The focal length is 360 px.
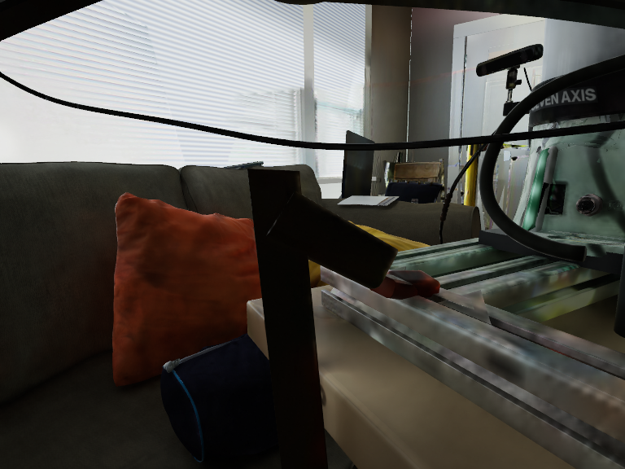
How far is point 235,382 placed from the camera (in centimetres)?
51.9

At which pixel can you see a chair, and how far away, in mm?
[398, 171], 2791 mm

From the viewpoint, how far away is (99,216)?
82.8cm

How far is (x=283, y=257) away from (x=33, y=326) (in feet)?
2.394

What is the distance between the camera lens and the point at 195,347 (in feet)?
2.497

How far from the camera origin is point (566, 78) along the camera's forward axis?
266 mm

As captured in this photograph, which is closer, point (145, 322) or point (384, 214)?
point (145, 322)

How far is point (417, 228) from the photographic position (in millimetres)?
1324

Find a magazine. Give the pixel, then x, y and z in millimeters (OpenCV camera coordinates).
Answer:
(373, 199), at (268, -154, 1583)

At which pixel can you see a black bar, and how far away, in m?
[277,234], 0.170 m

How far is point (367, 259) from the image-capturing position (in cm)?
19.3

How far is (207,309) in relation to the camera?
30.26 inches

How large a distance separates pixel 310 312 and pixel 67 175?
2.827 ft

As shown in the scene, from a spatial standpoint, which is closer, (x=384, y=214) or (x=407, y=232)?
(x=407, y=232)

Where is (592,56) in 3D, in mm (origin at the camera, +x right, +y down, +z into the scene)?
(219, -139, 284)

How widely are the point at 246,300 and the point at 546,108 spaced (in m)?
0.695

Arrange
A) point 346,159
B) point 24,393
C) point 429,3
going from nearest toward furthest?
point 429,3
point 24,393
point 346,159

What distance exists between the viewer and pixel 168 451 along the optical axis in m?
0.544

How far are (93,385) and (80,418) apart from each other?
3.67 inches

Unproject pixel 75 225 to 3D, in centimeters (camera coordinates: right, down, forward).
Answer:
(-50.9, -2.0, 78.0)
